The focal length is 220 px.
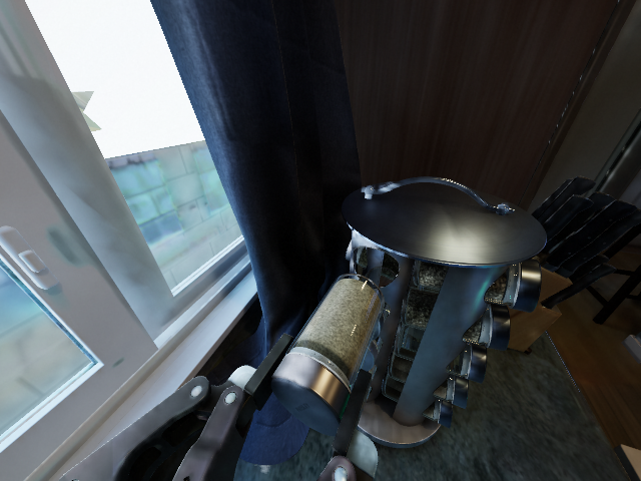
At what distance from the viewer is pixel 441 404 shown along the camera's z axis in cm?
29.6

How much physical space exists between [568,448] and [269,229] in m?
0.528

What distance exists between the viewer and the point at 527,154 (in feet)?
1.647

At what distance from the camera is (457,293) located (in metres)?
0.188

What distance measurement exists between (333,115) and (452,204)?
9.04 inches

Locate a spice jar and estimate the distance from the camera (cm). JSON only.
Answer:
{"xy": [350, 325], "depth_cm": 13.5}

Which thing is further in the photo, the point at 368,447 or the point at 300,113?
the point at 300,113

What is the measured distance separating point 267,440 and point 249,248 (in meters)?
0.289

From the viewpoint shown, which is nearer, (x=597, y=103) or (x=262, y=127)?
(x=262, y=127)

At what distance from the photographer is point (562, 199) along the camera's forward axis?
0.326 meters

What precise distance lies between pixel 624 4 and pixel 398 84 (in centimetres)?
35.1

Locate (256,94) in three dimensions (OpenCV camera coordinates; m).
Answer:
(-0.067, -0.153, 0.235)

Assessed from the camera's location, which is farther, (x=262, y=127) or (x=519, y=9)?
(x=519, y=9)

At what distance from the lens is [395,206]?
221mm

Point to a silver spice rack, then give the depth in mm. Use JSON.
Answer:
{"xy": [446, 238], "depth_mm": 174}

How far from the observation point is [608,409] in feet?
3.682

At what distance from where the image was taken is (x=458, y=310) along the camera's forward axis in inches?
7.75

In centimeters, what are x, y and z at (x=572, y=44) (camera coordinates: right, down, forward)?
(45.5, -35.4, 40.4)

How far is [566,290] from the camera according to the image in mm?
355
